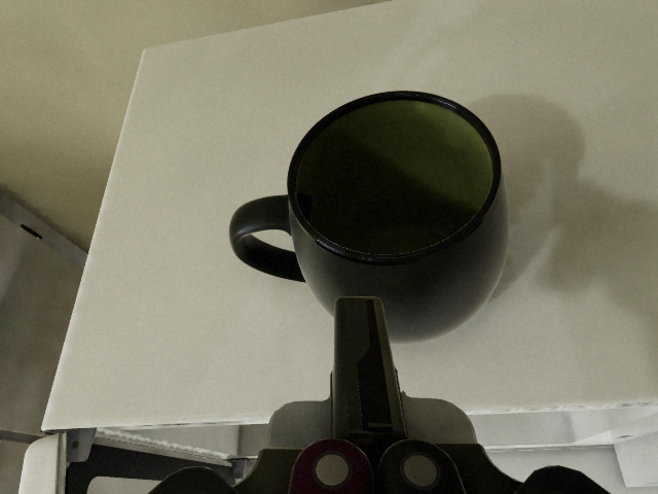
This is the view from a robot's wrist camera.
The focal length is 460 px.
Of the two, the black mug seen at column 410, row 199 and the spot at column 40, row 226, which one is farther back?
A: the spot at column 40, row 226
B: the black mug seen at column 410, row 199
A
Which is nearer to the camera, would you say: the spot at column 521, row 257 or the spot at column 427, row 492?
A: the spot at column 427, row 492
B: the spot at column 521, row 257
A
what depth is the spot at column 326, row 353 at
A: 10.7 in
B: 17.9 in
A
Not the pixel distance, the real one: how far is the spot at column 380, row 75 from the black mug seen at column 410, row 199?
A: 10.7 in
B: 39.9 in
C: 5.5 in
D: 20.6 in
C
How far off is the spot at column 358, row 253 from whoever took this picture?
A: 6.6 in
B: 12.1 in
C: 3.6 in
A
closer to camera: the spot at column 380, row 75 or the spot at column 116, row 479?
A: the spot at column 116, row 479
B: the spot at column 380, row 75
A
